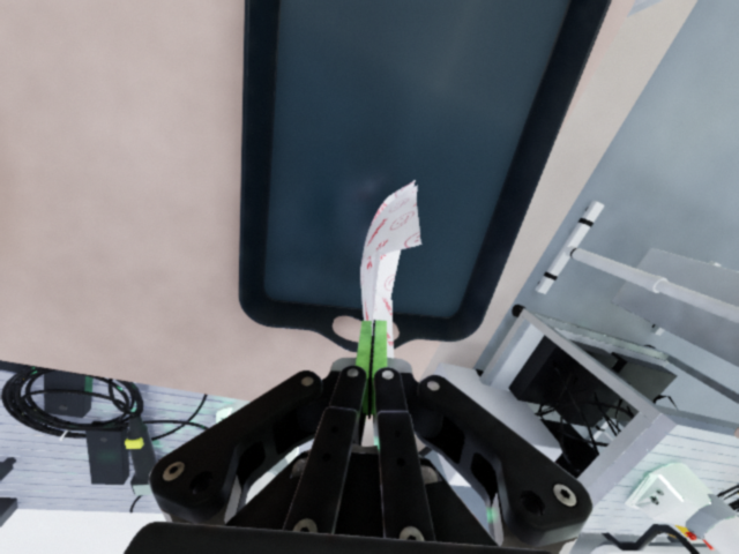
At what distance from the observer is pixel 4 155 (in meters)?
0.24

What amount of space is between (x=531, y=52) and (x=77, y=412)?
826mm

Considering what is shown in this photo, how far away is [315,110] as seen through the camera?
254mm

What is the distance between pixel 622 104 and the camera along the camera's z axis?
3.856 ft

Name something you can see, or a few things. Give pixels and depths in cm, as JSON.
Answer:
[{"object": "white printed paper", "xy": [389, 223], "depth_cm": 17.9}]

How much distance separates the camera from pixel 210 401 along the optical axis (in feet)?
1.76

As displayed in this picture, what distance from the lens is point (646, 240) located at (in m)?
1.48

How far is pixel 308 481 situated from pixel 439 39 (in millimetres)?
328

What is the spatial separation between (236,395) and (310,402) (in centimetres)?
33.0

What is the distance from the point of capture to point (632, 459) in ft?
2.87

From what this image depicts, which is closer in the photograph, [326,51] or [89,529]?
[326,51]

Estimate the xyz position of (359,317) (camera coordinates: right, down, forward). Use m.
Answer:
(-0.012, 0.050, 0.336)

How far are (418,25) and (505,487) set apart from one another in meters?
0.32

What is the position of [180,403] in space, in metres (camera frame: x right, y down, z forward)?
(-0.361, 0.242, 0.527)

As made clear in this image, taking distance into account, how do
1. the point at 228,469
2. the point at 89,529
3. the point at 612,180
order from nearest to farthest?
the point at 228,469, the point at 89,529, the point at 612,180

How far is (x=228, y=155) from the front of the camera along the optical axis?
0.862ft

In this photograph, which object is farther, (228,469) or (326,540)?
(228,469)

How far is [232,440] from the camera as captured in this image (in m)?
0.09
